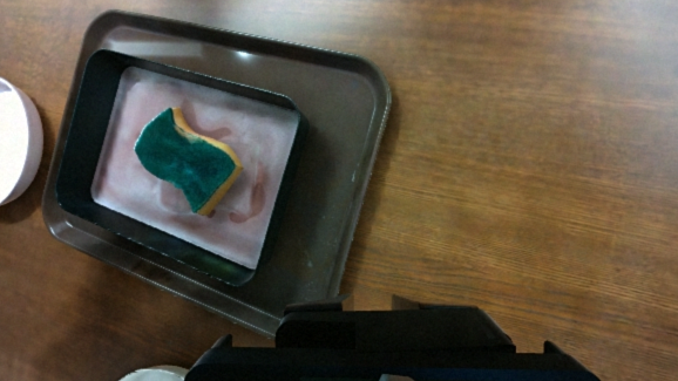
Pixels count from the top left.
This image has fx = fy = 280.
distance camera the black tray @ <120, 94>
Use cm. Just the number. 35.4
What's the camera depth reading for the point at <100, 326>? Use cm. Just the number. 39.3
For the point at <503, 129> and the point at <144, 156>, whose distance to the camera is larger? point at <144, 156>
Along the viewing direction, how far away is the point at <72, 378>? Use cm. Just the number. 40.9
The point at <381, 169> — depth? Use cm. Just the number. 27.5
Estimate the distance that separates the black tray @ <120, 94> and the point at <503, 129>. Use cm. Just the number. 43.4
